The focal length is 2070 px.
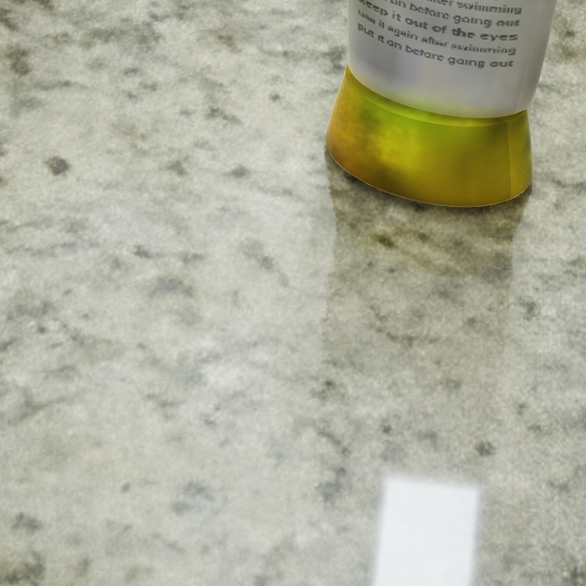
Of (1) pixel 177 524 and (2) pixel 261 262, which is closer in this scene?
(1) pixel 177 524

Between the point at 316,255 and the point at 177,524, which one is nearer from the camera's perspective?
the point at 177,524

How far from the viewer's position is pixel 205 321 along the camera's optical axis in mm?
506

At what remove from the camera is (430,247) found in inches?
20.70

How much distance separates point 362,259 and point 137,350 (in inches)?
2.49

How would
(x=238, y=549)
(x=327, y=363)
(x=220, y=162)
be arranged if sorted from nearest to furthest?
(x=238, y=549) → (x=327, y=363) → (x=220, y=162)

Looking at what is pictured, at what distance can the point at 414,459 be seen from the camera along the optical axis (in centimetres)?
47.9

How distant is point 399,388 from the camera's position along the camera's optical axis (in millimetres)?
493

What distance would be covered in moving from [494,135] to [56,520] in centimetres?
14.8

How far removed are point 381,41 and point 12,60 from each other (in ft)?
0.376

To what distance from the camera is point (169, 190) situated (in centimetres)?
53.7

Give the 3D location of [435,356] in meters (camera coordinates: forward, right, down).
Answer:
(0.501, 0.034, 0.015)

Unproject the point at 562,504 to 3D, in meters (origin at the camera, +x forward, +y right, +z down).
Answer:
(0.471, 0.061, 0.048)

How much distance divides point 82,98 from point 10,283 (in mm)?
70

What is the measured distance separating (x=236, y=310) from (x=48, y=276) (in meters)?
0.048

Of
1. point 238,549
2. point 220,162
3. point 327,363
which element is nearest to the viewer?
point 238,549

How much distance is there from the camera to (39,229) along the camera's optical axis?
52.6 centimetres

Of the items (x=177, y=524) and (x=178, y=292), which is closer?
(x=177, y=524)

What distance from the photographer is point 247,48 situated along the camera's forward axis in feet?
1.892

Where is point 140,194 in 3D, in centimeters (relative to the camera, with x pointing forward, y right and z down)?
(53.6, -3.9, -2.5)

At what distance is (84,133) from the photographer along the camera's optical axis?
55.1 cm

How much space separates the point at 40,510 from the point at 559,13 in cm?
22.3

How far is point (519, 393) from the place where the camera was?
49.4 centimetres
